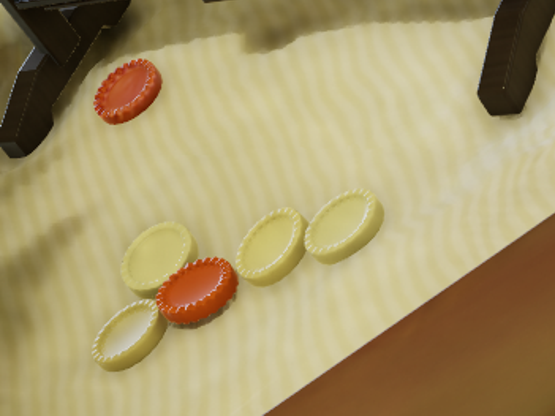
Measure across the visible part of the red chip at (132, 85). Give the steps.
Real size ≈ 3.2 cm
Endpoints: (101, 117), (153, 65)
Apparent size = √((153 - 101)² + (117 - 65)²) = 74 px
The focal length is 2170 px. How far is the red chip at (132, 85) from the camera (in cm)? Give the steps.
Depth = focal length × real size / apparent size = 2170 × 3.2 / 74 = 93.8 cm
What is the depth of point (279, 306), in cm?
80.5
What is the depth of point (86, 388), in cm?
82.4
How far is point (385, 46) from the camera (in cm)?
87.6
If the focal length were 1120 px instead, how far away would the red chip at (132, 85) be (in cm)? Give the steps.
Depth = focal length × real size / apparent size = 1120 × 3.2 / 74 = 48.4 cm
